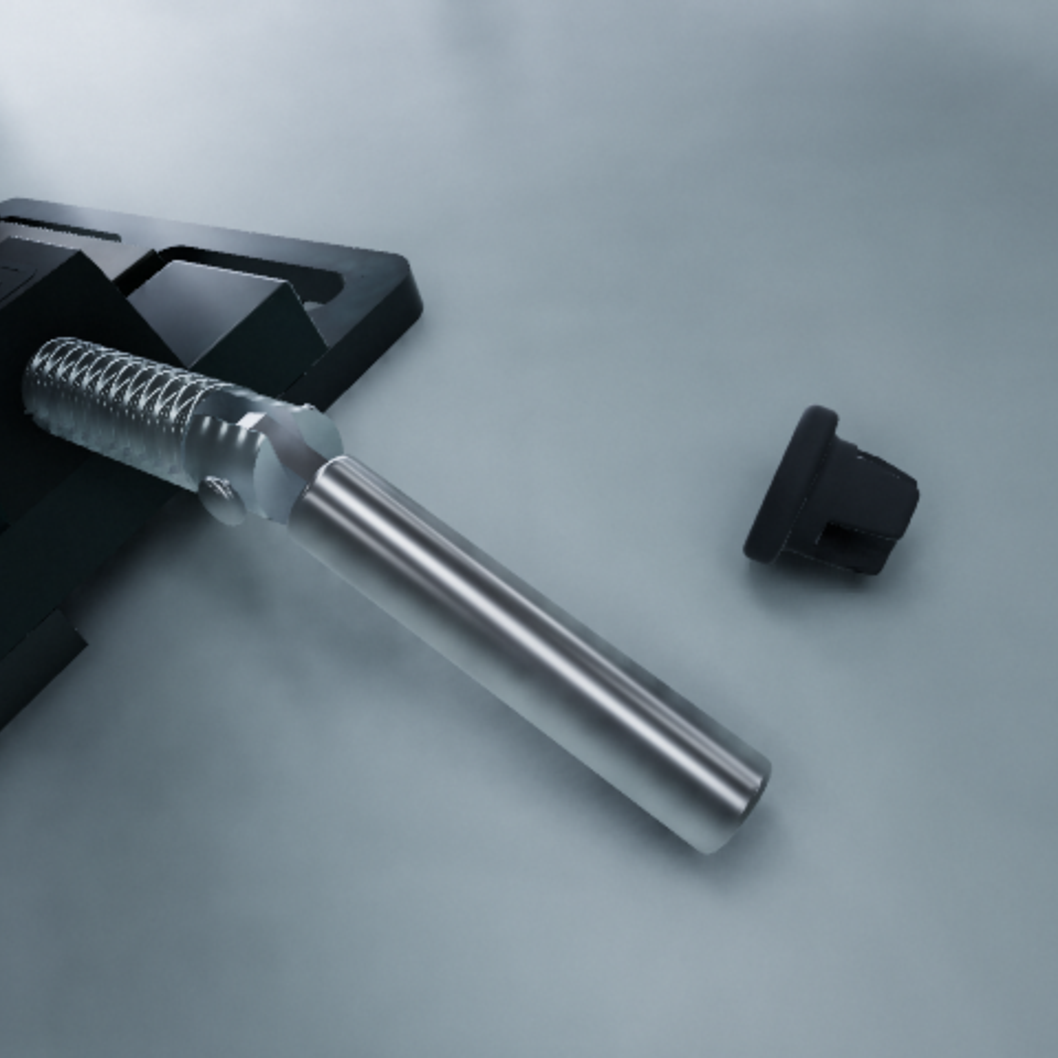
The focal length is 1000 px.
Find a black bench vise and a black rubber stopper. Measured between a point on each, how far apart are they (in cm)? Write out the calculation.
Black bench vise: at (87, 417), depth ≈ 11.8 cm
Black rubber stopper: at (829, 503), depth ≈ 10.7 cm
Offset across the image ≈ 8.4 cm
Depth offset = 11.8 - 10.7 = 1.1 cm
Total distance = sqrt(offset across the image^2 + depth offset^2) = sqrt(8.4^2 + 1.1^2) = 8.5 cm
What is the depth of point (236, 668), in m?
0.134
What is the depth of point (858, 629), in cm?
11.0
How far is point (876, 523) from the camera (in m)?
0.106
